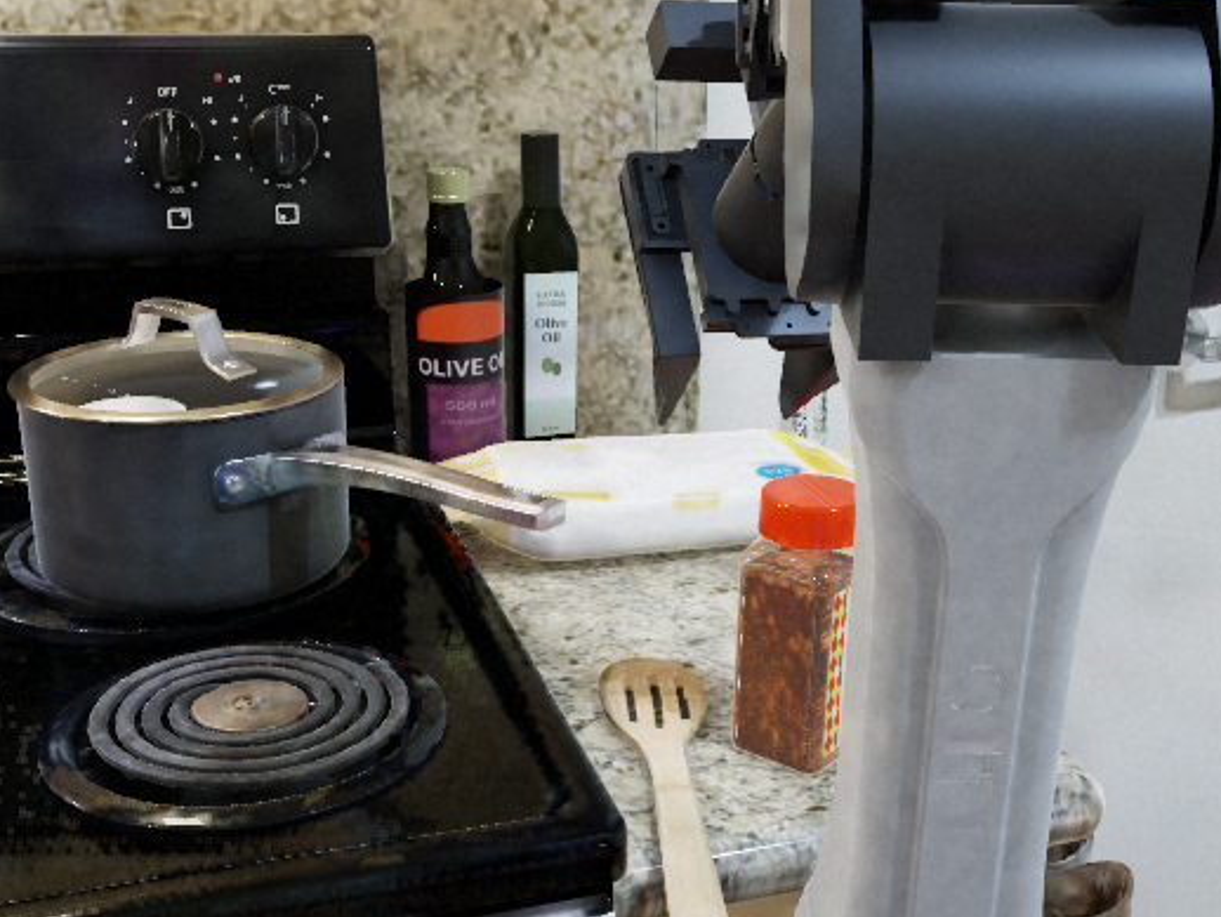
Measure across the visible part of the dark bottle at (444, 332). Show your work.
Actual size ~ 7.2 cm
Edge pixels: (405, 334), (503, 330)
Size in the image = sqrt((503 - 405)**2 + (334 - 330)**2) = 98 px
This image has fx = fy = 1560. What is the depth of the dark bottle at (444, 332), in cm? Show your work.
Depth = focal length * actual size / size in the image = 1560 * 7.2 / 98 = 114.6 cm
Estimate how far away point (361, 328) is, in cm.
114.2
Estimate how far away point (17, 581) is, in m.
0.91
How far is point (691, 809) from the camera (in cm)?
77.6
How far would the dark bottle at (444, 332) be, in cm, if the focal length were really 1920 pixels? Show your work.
Depth = focal length * actual size / size in the image = 1920 * 7.2 / 98 = 141.1 cm
